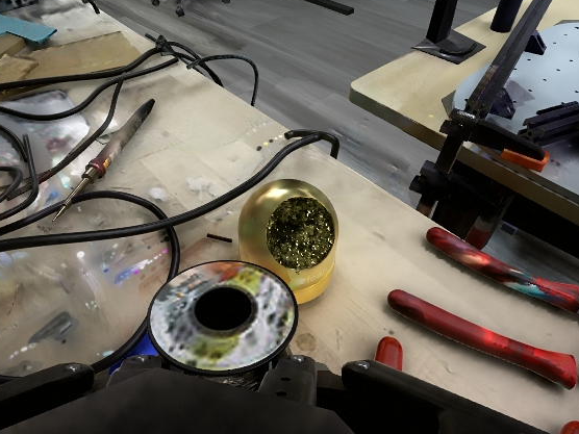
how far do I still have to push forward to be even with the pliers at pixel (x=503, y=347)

3 inches

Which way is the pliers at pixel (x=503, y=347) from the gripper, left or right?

right

